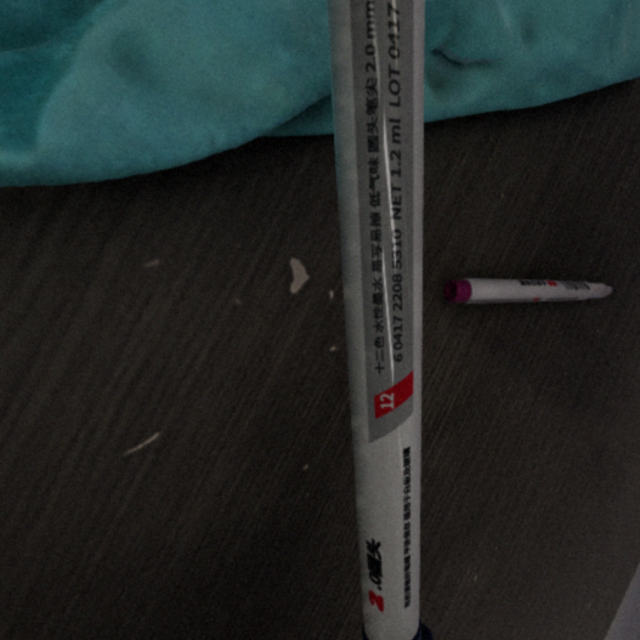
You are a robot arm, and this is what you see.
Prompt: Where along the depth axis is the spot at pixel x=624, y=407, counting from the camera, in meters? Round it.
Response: 0.23

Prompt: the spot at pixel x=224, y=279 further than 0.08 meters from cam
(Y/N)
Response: Y

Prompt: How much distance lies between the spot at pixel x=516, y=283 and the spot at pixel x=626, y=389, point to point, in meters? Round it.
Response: 0.18

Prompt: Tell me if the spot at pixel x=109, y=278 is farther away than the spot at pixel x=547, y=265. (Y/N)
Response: N

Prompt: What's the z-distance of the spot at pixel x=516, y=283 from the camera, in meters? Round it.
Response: 0.15

